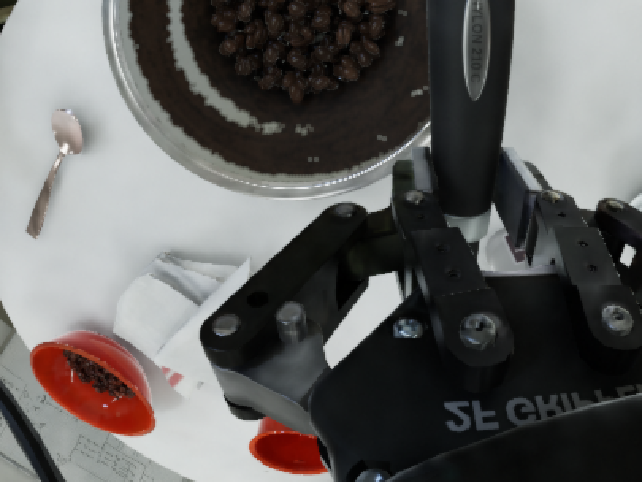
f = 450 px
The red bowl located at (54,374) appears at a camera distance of 46.9 centimeters.
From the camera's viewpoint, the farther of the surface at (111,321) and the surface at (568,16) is the surface at (111,321).
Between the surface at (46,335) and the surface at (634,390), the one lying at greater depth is the surface at (46,335).
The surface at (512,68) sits 26.2 centimeters from the camera.
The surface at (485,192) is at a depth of 14.6 centimeters.
